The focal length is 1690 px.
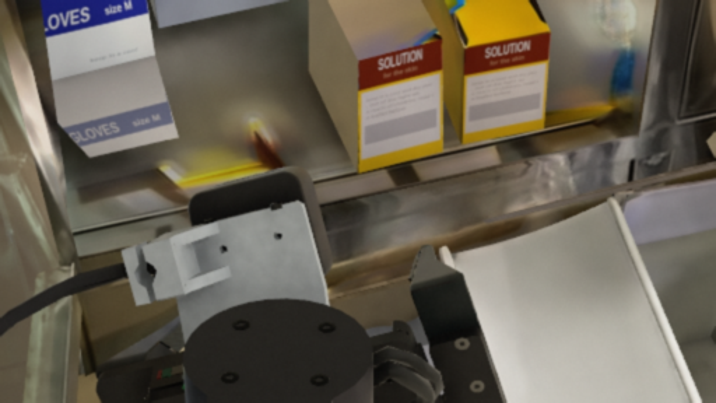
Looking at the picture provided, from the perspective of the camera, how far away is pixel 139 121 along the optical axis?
3.510 feet

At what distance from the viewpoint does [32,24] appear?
0.85m

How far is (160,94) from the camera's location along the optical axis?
3.521ft

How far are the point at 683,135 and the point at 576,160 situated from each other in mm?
72

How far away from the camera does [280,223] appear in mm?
580

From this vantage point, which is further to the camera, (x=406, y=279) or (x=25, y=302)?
(x=406, y=279)

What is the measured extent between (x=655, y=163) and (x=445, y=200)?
143mm

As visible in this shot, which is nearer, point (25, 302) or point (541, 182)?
point (25, 302)

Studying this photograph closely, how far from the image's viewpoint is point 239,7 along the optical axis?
1150mm

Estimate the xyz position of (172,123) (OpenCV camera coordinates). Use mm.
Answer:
(-118, -49, 1074)

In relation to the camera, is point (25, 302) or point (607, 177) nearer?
point (25, 302)

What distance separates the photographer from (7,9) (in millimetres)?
831

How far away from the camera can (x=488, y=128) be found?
3.446 ft

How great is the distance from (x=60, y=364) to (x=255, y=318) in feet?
1.39

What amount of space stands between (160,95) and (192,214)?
49.2cm

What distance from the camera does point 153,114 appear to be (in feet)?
3.52

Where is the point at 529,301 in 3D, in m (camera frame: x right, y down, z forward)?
(0.101, 0.059, 0.998)
